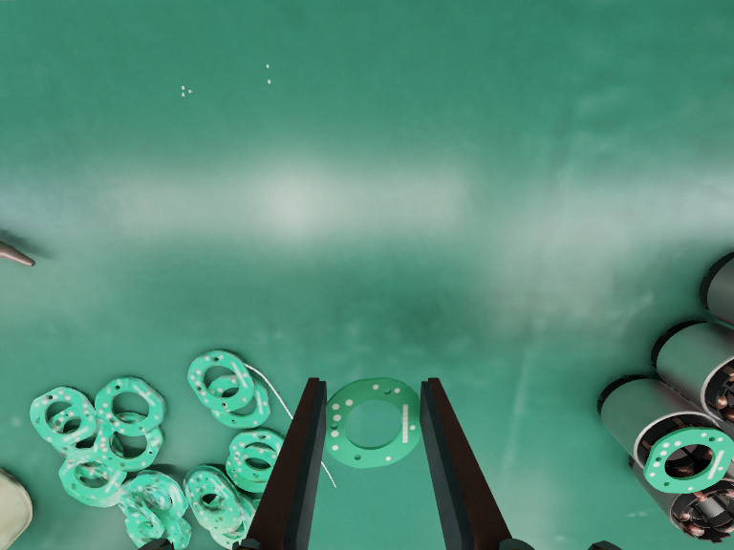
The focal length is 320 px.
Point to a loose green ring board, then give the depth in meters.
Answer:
[158,532], 0.235 meters

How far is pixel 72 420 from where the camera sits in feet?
0.747

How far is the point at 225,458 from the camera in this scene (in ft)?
0.769

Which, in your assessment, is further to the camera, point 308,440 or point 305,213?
point 305,213

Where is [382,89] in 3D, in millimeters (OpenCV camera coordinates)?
(8, -91, 157)

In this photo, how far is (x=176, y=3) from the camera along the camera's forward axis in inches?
5.85

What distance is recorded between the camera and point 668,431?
0.165 meters

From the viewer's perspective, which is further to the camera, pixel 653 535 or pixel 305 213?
pixel 653 535

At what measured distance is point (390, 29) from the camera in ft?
0.489

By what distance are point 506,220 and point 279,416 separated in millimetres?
192

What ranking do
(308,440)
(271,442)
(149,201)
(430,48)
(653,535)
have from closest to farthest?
(308,440), (430,48), (149,201), (271,442), (653,535)

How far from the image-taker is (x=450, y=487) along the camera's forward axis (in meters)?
0.087

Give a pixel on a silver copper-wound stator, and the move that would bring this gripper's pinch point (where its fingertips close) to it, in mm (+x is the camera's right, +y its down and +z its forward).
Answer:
(653,412), offset (153, 22, 40)

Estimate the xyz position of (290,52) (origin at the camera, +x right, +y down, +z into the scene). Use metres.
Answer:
(-0.037, -0.107, 0.153)

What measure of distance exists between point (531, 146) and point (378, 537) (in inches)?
11.75

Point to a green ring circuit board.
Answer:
[365, 391]

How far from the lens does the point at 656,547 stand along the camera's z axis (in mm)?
249

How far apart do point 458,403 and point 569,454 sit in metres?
0.090

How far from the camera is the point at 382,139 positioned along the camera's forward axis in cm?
16.4

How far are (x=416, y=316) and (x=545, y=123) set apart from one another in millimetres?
121
